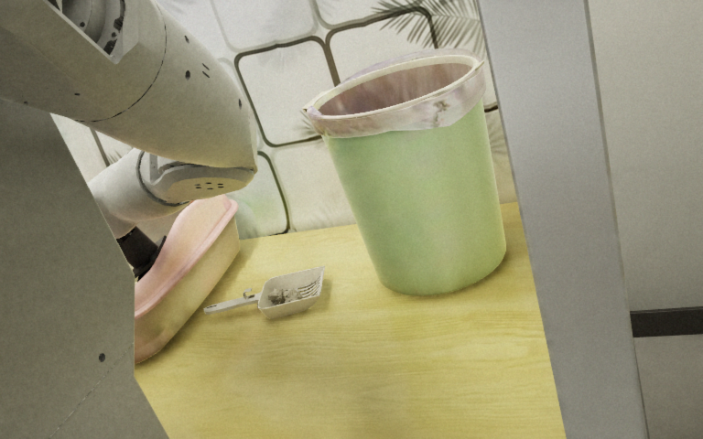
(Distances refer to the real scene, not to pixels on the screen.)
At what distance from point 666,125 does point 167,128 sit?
1379mm

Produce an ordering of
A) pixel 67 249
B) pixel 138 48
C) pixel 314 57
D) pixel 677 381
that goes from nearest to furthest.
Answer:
pixel 138 48 → pixel 67 249 → pixel 314 57 → pixel 677 381

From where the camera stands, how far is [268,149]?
1260 mm

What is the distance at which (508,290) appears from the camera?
0.902m

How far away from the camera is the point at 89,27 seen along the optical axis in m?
0.399

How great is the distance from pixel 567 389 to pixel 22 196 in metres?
0.464

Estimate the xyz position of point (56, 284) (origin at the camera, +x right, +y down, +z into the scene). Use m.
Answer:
(-0.252, 0.056, 0.525)

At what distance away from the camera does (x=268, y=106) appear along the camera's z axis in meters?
1.213

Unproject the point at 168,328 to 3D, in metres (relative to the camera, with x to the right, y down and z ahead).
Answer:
(-0.312, 0.187, 1.050)

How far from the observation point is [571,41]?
35.4 centimetres

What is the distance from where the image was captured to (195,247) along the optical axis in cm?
112.0

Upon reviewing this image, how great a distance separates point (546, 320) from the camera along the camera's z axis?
1.480 ft

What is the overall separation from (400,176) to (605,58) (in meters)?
0.895

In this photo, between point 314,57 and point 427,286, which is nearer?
point 427,286

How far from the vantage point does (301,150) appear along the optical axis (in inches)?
48.74

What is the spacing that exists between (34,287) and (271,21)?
2.454ft

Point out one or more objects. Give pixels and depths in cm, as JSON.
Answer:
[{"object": "bin liner bag", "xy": [459, 101], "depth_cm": 81.5}, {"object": "litter scoop", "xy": [294, 280], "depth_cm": 109.3}, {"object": "green trash bin", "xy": [441, 224], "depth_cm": 88.0}]

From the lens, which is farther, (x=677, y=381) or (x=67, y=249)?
(x=677, y=381)
